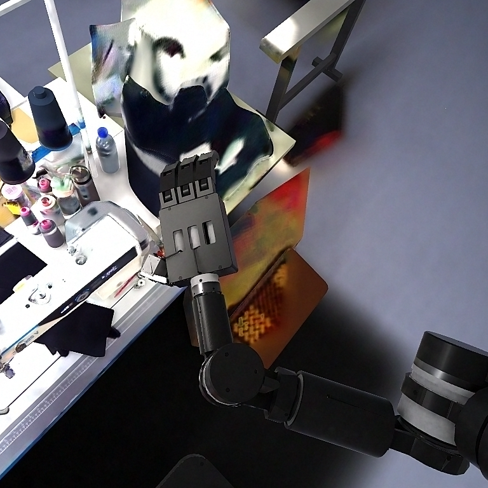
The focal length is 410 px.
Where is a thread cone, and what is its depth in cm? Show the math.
Pixel: (51, 128)
Endpoints: (33, 88), (60, 150)
Size in the image = √((60 − 33)² + (150 − 88)²) = 68 px
Actual size ≈ 18.2 cm
Depth = focal length × actual size ÷ size in the image = 410 × 18.2 ÷ 68 = 109.7 cm
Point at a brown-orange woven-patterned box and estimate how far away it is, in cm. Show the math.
Pixel: (258, 318)
Endpoints: (254, 288), (300, 325)
Size in the image = √((300 − 254)² + (325 − 288)²) = 59 px
Actual size ≈ 22.2 cm
Depth = focal length × actual size ÷ size in the image = 410 × 22.2 ÷ 59 = 154.3 cm
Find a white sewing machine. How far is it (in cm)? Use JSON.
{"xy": [110, 246], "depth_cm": 108.5}
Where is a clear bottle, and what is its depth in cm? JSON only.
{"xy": [107, 154], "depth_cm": 131.9}
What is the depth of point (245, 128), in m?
1.568
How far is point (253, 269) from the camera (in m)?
1.650
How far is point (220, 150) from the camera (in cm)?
148.1
